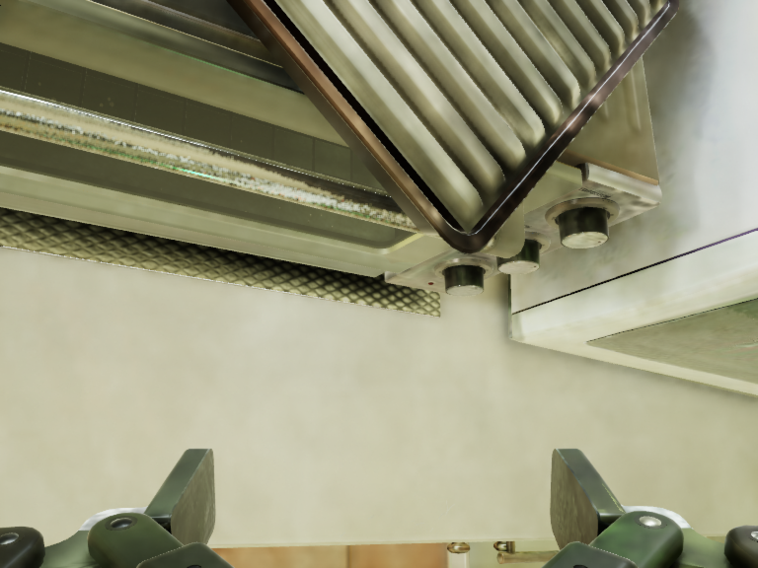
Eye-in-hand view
- What would it take, sideways and vertically, for the arm to point at the point at [736, 151]? A rough figure will do. Tell me briefly.
- 0.24 m right and 0.09 m up, roughly.
- Relative distance to fingertips: is the point at [37, 127] or the point at [372, 273] closer? Answer in a sentence.
- It's the point at [37, 127].
- distance from camera to the point at [736, 151]? A rough figure will do. Tell me briefly.
- About 0.49 m.
